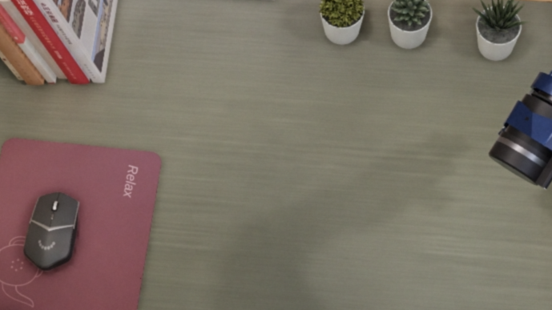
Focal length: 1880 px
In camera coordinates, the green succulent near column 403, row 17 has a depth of 8.0 ft.
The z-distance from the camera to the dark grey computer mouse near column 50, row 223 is 7.8 ft.
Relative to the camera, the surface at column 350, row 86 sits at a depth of 8.1 ft.
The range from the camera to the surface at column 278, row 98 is 8.1 ft.
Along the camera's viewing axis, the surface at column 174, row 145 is 8.0 ft out.
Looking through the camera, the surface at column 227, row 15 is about 8.3 ft away.
